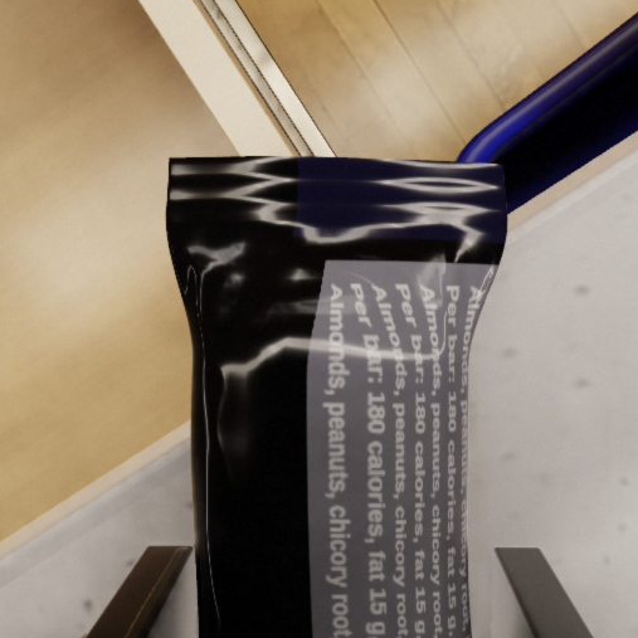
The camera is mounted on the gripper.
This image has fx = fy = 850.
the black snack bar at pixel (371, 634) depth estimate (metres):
0.111
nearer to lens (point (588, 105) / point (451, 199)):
point (451, 199)
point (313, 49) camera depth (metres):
0.995
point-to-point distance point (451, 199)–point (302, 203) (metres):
0.020
